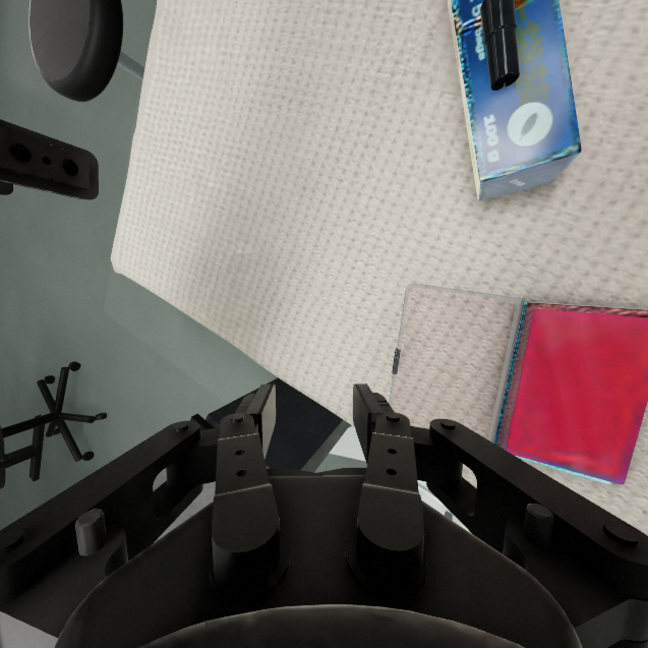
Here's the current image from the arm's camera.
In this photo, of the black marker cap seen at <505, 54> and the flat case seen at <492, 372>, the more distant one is the flat case.
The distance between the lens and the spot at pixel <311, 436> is 43.6 centimetres.
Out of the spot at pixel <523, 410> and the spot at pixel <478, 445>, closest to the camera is the spot at pixel <478, 445>.
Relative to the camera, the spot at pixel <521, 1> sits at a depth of 16.9 centimetres.
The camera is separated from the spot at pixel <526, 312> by 21.7 centimetres.
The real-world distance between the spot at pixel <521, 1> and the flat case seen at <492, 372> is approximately 22.8 centimetres.
